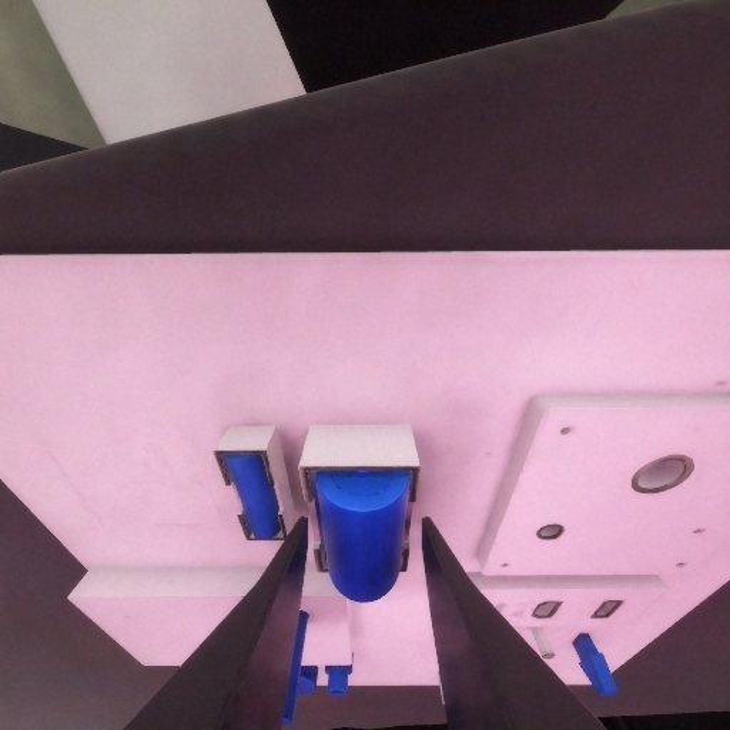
The small blue block near 586,650: offset from the fingertips, in the hand frame?
A. left 161 mm, up 151 mm, forward 80 mm B. left 161 mm, down 151 mm, forward 80 mm C. right 161 mm, down 151 mm, forward 80 mm D. right 161 mm, up 151 mm, forward 80 mm

C.

Give the straight-line distance between the thin blue rod near 261,494 and the tool tip.
A. 42 mm B. 27 mm C. 18 mm D. 11 mm

A.

Find the left/right offset of the spot at 556,23 relative to the tips of the gripper.
A. right 84 mm B. left 84 mm

A.

Find how much the spot at 484,23 is above or below the end effector axis, per the wrist camera.
A. up 194 mm B. down 194 mm

A.

How far across, left or right, is the spot at 484,23 from the jaws?
A. right 46 mm B. left 46 mm

A.

Is it an upward or downward move in the gripper's image to point at the spot at 556,23?
A. up B. down

A.

Tool frame: the spot at 116,583's up/down offset from the tool axis?
A. up 62 mm B. down 62 mm

B.

Along the line the hand is pointing, how far ahead of the fingertips does the spot at 556,23 lie?
A. 32 mm B. 69 mm C. 15 mm

A.

